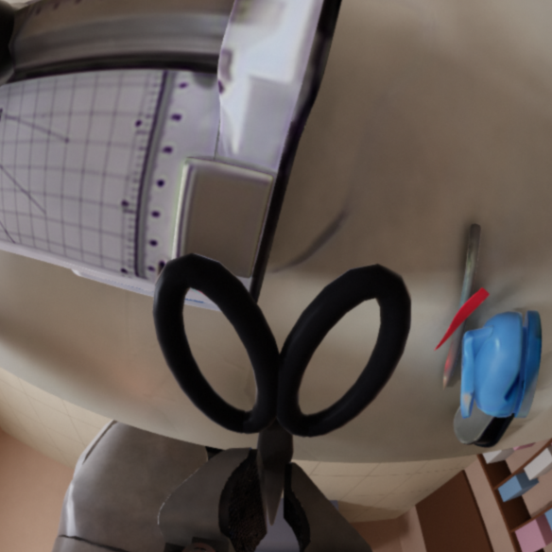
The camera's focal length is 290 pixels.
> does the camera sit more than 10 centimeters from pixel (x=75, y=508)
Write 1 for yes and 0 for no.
1
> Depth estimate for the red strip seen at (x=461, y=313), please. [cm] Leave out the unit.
16.6
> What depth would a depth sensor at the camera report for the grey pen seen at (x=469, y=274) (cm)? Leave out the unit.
15.8
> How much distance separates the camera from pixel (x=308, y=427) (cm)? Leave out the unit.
8.0
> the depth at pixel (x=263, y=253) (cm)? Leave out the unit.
9.4
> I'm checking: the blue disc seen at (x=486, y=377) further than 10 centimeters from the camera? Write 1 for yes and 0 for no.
1
